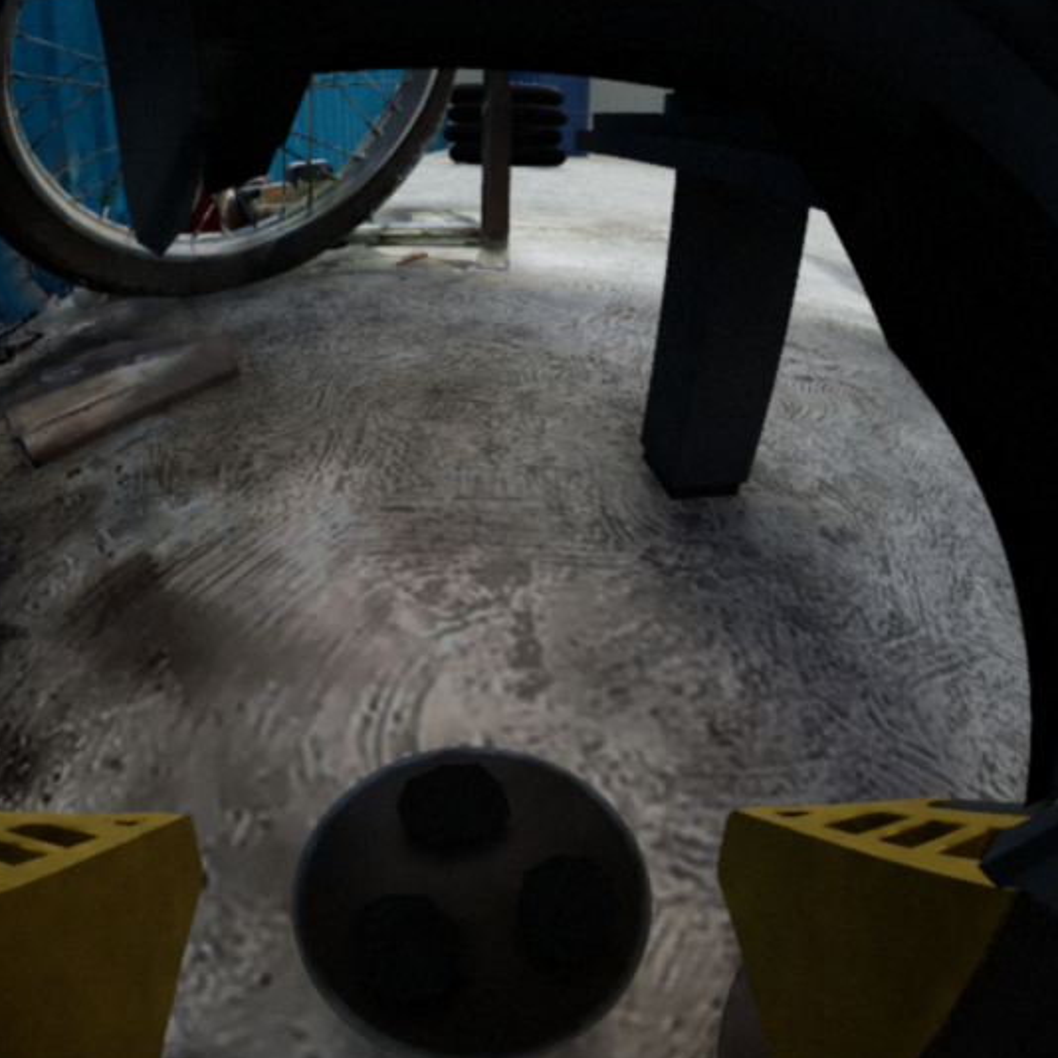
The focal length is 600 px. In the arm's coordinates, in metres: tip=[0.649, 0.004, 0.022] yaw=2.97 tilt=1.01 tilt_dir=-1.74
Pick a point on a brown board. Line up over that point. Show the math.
Brown board: at (36, 405)
Going straight down, the gripper lands at: (463, 866)
Gap right in the image: about -0.294 m
Gap up in the image: about 0.294 m
Image right, in the arm's axes = (cos(yaw), sin(yaw)) = (cos(2.97), sin(2.97)) = (-0.985, 0.171)
Image up, in the arm's axes = (-sin(yaw), cos(yaw)) = (-0.171, -0.985)
Move = gap right * image right + gap up * image up = -0.294 * (-0.985, 0.171) + 0.294 * (-0.171, -0.985) = (0.239, -0.340) m
New position = tip + move = (0.649, 0.004) + (0.239, -0.340) = (0.888, -0.336) m
Distance to move = sqrt(0.239^2 + (-0.340)^2) = 0.416 m
Already lined up (within 0.02 m)? 0.416 >= 0.02, so no
